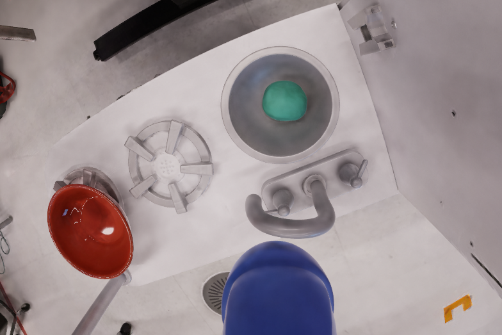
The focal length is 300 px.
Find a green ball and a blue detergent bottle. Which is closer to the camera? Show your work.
Green ball: pixel (279, 98), depth ≈ 40.2 cm
Blue detergent bottle: pixel (278, 312), depth ≈ 9.3 cm
Compare the depths: 9.3 < 40.2
Answer: blue detergent bottle
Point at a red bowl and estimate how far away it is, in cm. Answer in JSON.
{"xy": [105, 255], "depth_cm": 43.6}
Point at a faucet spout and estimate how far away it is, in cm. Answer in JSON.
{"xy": [283, 227], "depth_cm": 28.6}
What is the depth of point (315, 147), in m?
0.422
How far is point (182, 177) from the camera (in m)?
0.423
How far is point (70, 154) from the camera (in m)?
0.415
